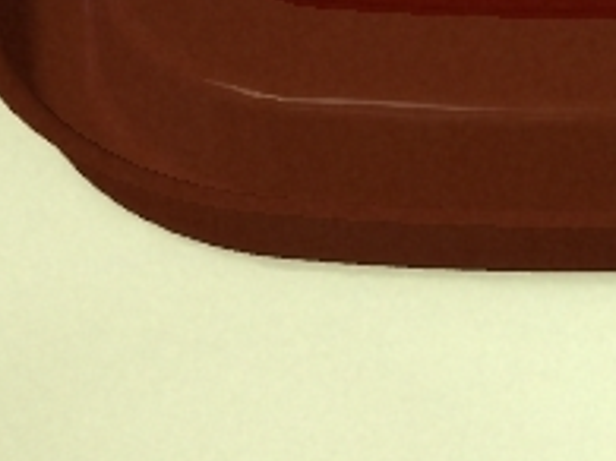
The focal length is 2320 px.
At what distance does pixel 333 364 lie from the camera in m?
0.210

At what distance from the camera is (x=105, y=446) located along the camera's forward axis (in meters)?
0.206

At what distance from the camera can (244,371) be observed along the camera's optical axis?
0.691ft

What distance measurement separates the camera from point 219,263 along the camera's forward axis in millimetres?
220

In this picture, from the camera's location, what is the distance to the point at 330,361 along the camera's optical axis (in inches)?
8.29

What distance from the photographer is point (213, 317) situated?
0.706 ft

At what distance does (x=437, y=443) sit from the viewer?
0.204 m

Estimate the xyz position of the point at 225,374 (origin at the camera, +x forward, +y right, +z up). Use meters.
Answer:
(0.211, -0.007, -0.013)

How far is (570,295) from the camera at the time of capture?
0.702 feet

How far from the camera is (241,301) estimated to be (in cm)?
21.6

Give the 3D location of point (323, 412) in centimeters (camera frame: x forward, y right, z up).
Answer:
(20.7, 0.1, -1.6)

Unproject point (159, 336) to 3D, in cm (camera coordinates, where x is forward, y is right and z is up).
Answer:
(21.4, -1.3, -1.0)
